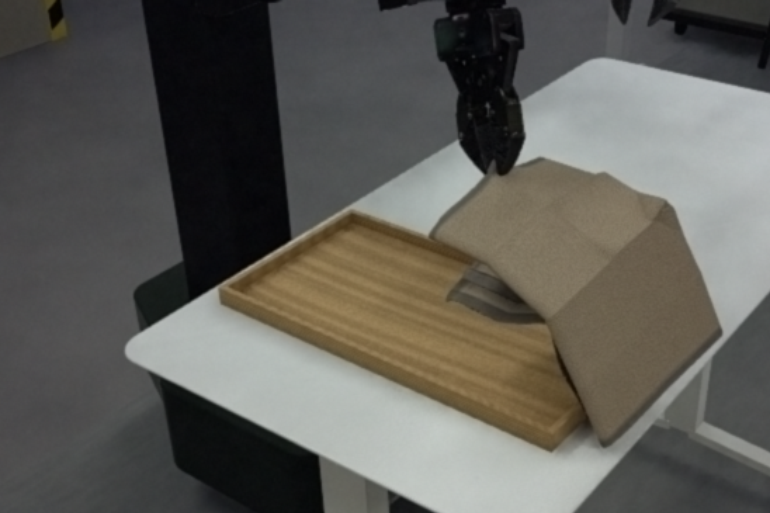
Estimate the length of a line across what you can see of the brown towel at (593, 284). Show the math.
True size ≈ 30.4 cm
Opposite edges: (481, 179), (685, 371)
Size in the image = √((685 - 481)² + (371 - 179)²) = 280 px
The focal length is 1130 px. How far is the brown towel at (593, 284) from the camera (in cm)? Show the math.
Depth = focal length · true size / size in the image = 1130 · 30.4 / 280 = 122.7 cm
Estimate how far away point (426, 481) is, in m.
1.153
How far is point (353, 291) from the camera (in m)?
1.450
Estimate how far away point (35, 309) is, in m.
2.888
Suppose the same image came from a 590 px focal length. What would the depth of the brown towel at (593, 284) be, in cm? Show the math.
Depth = focal length · true size / size in the image = 590 · 30.4 / 280 = 64.1 cm
